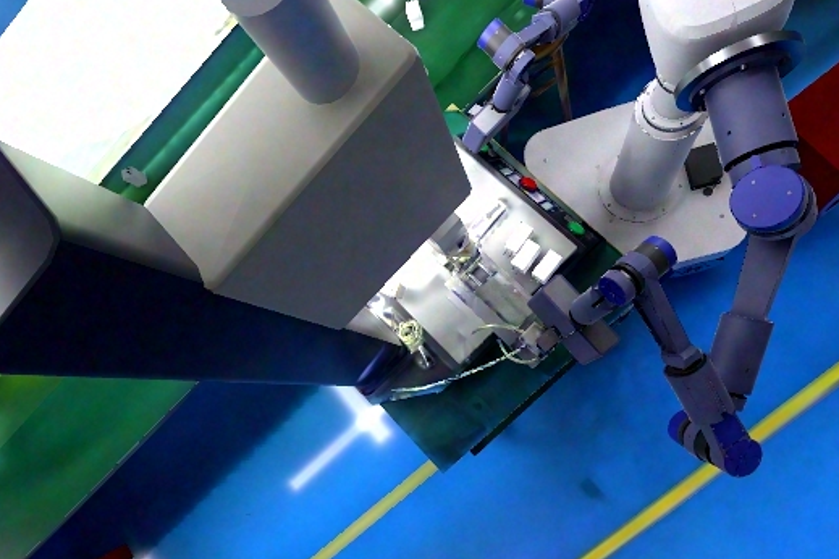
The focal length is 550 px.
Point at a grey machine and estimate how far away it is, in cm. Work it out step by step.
Location: (252, 228)
Endpoints: (88, 378), (419, 55)
Size in the image = √((419 − 88)² + (378 − 55)²) = 462 px
Physical size ≈ 43.2 cm
Distance from the camera = focal length × physical size ÷ size in the image = 550 × 43.2 ÷ 462 = 51.4 cm
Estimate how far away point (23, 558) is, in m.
1.800
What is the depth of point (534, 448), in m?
2.103
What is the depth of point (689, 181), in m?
1.712
